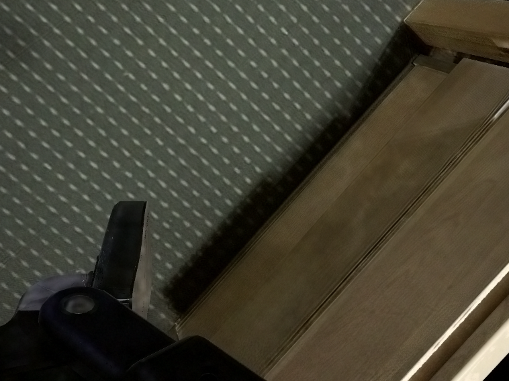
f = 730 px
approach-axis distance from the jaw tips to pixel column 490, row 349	11.6 in.
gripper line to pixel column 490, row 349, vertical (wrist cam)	Down: 10.3 in.
